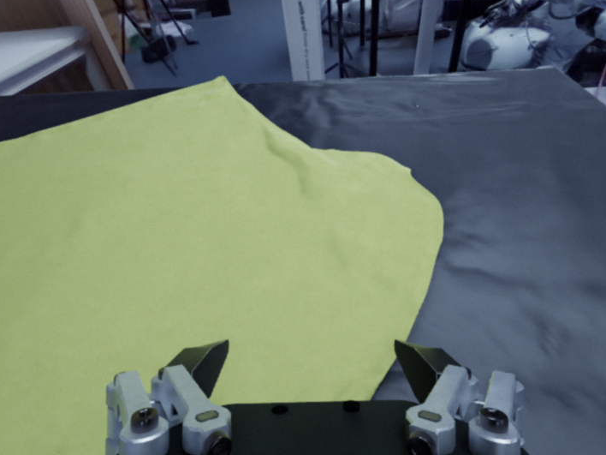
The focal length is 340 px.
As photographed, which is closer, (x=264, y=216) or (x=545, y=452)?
(x=545, y=452)

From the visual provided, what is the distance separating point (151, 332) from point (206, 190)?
0.554ft

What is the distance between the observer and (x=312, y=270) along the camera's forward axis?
0.928ft

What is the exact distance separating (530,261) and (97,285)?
0.356 metres

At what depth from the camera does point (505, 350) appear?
0.735ft

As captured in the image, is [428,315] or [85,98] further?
[85,98]

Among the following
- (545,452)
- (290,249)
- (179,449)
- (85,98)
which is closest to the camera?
(179,449)

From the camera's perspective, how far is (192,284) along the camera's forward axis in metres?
0.284

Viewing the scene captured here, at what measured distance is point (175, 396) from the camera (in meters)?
0.095

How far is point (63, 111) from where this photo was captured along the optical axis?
58.6 centimetres

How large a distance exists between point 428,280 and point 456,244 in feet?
0.174

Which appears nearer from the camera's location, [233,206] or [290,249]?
[290,249]

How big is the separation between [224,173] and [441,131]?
272 mm

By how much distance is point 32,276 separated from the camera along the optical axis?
30.7 centimetres

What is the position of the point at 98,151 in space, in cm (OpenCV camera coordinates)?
(-27.7, -10.4, 46.7)

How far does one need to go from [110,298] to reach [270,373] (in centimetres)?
15.1

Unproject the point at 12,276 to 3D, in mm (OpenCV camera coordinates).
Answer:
(-259, 43, 309)

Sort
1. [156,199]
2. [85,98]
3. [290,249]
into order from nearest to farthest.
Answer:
[290,249] → [156,199] → [85,98]

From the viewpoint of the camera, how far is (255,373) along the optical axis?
225 millimetres

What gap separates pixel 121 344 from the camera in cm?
24.8

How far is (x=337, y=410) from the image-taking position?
95mm

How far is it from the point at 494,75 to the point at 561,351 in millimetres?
469

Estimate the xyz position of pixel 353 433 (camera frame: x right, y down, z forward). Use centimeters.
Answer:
(1.2, 5.0, 8.5)
